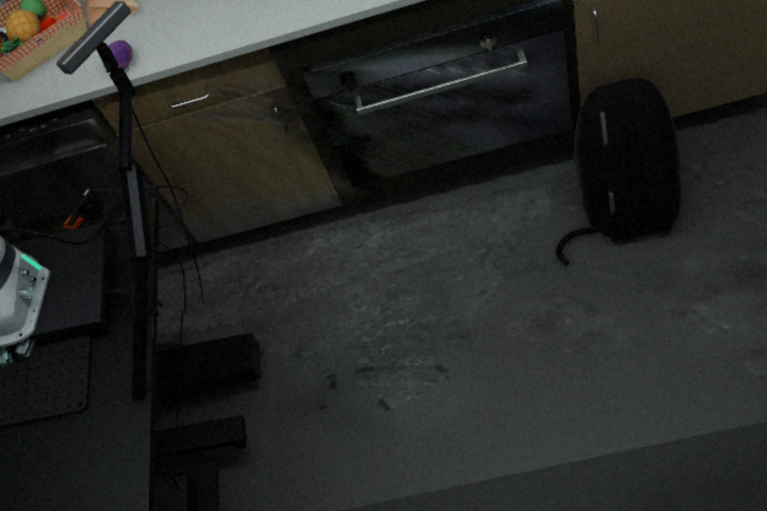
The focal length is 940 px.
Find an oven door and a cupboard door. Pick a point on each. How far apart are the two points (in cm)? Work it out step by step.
Oven door: at (444, 108), depth ≈ 248.2 cm
Cupboard door: at (228, 188), depth ≈ 268.4 cm
Offset across the image ≈ 62.4 cm
Depth offset = 268.4 − 248.2 = 20.2 cm
Total distance = √(offset across the image² + depth offset²) = √(62.4² + 20.2²) = 65.6 cm
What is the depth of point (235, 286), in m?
2.898
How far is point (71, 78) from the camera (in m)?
2.325
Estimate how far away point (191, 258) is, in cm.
300.3
